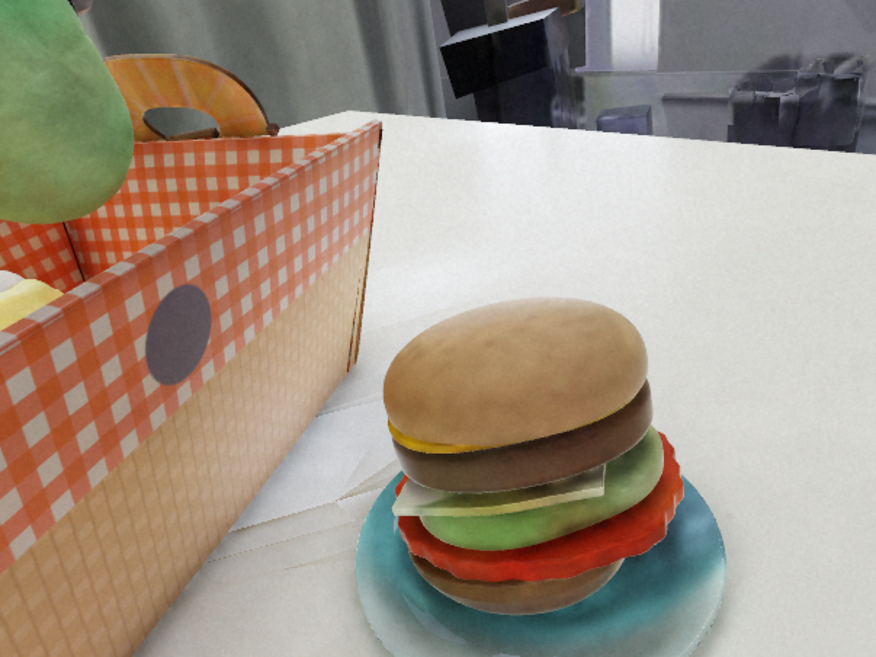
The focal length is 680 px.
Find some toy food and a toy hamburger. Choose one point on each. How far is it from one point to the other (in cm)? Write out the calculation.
Toy food: pixel (551, 521), depth ≈ 15.8 cm
Toy hamburger: pixel (591, 356), depth ≈ 15.1 cm
Difference across the image ≈ 3.9 cm
Depth difference = 15.8 - 15.1 = 0.7 cm
Total distance = √(difference across the image² + depth difference²) = √(3.9² + 0.7²) = 4.0 cm
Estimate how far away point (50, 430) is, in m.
0.136
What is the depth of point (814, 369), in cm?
25.8
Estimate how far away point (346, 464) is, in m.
0.244
